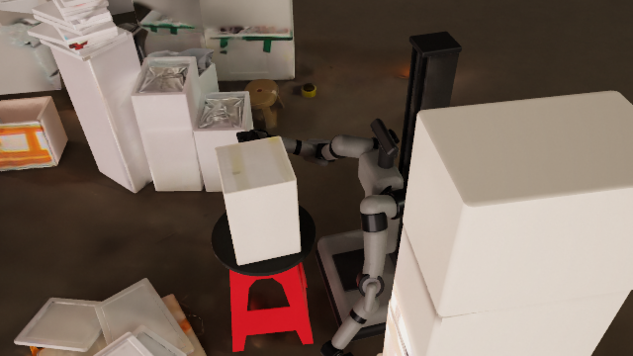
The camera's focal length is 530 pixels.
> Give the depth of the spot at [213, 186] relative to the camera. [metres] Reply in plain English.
The estimated depth of the spot at [213, 186] from the camera is 2.88 m.
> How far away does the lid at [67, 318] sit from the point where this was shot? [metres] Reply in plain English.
The lid at [67, 318] has a depth from the camera of 2.27 m.
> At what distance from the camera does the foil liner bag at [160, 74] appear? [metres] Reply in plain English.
In this image, the depth of the foil liner bag at [160, 74] is roughly 2.62 m.
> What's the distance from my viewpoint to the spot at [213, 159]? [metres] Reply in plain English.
From the viewpoint of this photo, the spot at [213, 159] is 2.74 m away.
